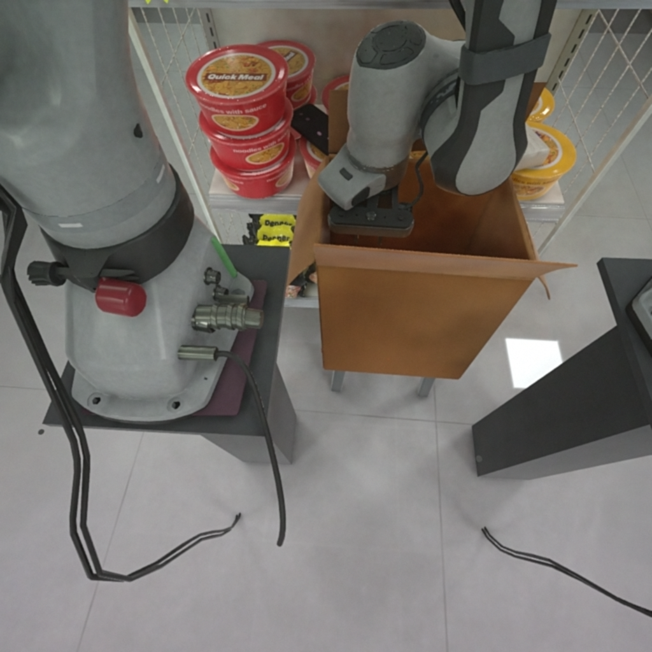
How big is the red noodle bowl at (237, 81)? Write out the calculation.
Actual size ~ 15.1 cm
Edge pixels: (188, 90), (285, 90)
Size in the image = 285 - 188 = 97 px
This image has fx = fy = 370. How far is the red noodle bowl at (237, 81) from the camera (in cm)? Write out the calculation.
Distance = focal length * actual size / size in the image = 370 * 15.1 / 97 = 57.6 cm
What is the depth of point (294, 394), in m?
1.080
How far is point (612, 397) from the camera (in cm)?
49.4
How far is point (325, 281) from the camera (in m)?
0.569
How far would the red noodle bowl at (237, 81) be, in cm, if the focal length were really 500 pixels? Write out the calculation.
Distance = focal length * actual size / size in the image = 500 * 15.1 / 97 = 77.8 cm
